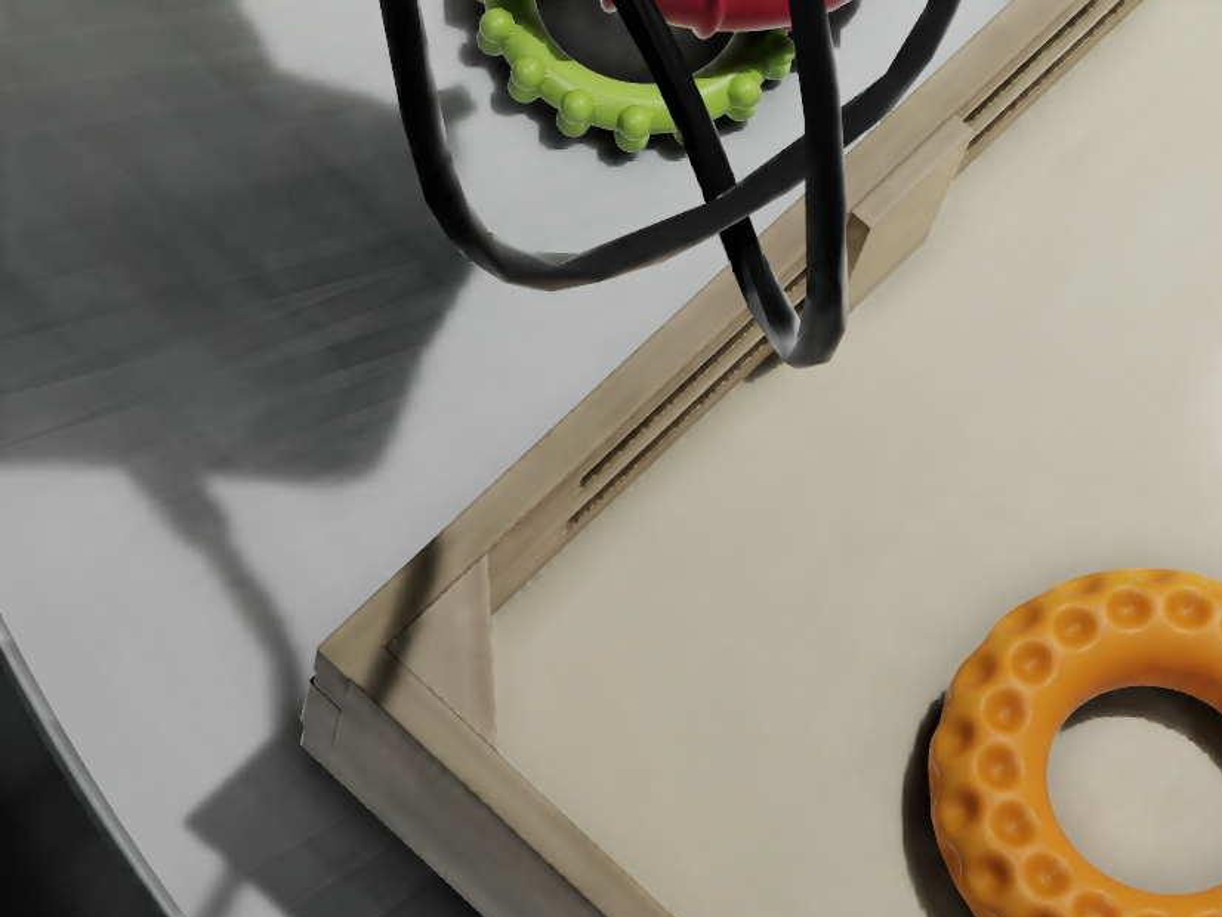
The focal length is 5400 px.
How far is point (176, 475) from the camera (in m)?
1.042
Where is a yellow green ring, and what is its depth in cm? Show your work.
Location: (588, 107)
Opposite edges: (480, 19), (649, 136)
Apparent size = sqrt((649 - 480)^2 + (136 - 19)^2) = 206 px
Real size ≈ 4.1 cm
Distance = focal length * real size / apparent size = 5400 * 4.1 / 206 = 107.5 cm
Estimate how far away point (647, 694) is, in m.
1.036
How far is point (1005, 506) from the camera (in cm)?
106.2
